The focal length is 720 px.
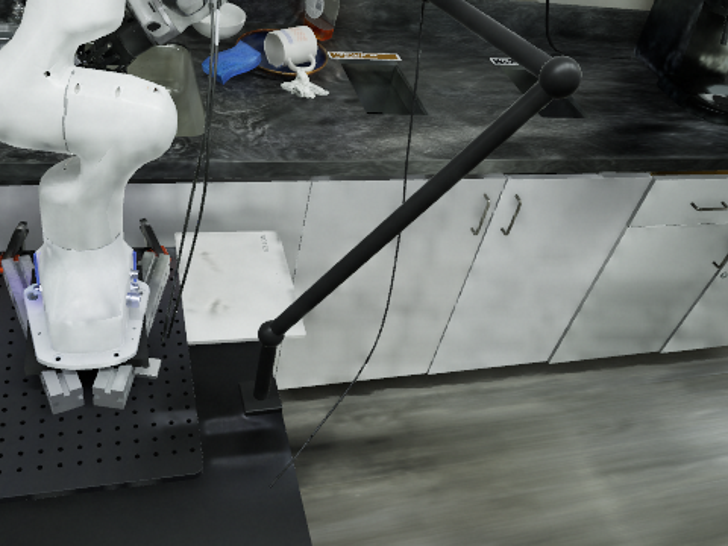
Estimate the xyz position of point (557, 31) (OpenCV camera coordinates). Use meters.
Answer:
(0.566, -0.709, 2.122)

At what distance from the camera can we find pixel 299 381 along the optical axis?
1951mm

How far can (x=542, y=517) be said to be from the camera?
1.95m

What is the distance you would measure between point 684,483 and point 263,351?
1618 mm

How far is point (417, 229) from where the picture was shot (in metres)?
1.67

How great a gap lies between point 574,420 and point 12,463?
1.69m

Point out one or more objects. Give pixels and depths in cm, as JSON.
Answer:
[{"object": "coffee machine", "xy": [692, 37], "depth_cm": 195.3}, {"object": "white printed mug", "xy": [290, 43], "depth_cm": 162.1}, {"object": "white cabinet door", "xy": [616, 325], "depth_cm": 218.3}, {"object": "crumpled white paper towel", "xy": [296, 87], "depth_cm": 159.3}]

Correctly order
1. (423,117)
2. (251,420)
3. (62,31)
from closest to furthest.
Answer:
(62,31)
(251,420)
(423,117)

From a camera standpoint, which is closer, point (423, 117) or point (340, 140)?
point (340, 140)

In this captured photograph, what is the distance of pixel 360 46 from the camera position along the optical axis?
1851 mm

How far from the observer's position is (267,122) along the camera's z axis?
1505mm

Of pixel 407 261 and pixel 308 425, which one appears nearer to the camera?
pixel 407 261

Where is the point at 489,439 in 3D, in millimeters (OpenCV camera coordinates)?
(364, 484, 2105)

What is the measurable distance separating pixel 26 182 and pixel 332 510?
1.08 metres

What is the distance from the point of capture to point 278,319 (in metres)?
1.01

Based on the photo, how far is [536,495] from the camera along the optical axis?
2.00 meters

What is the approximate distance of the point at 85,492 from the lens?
96.9 cm

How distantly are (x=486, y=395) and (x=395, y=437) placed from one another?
353mm
